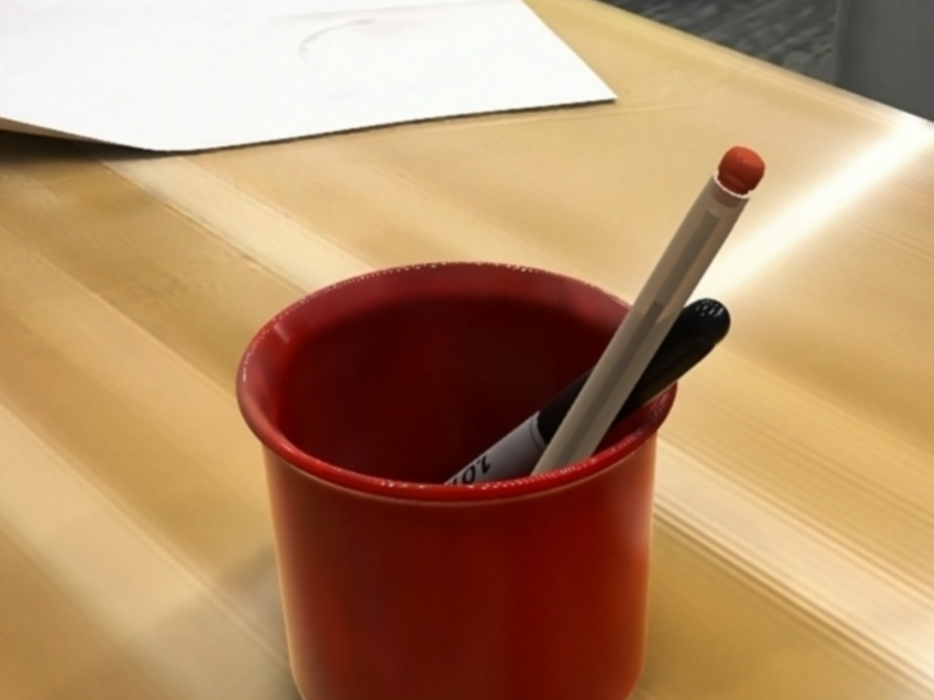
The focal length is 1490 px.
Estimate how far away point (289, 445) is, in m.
0.28
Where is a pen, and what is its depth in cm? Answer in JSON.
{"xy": [737, 184], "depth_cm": 24.6}
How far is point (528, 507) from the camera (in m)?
0.28
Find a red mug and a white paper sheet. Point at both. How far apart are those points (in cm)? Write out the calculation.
Red mug: pixel (544, 589), depth: about 29.0 cm
White paper sheet: pixel (66, 56), depth: about 65.5 cm
Difference across the image: about 29.8 cm
Depth difference = 65.5 - 29.0 = 36.5 cm
Distance = sqrt(difference across the image^2 + depth difference^2) = sqrt(29.8^2 + 36.5^2) = 47.1 cm
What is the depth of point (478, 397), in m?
0.35
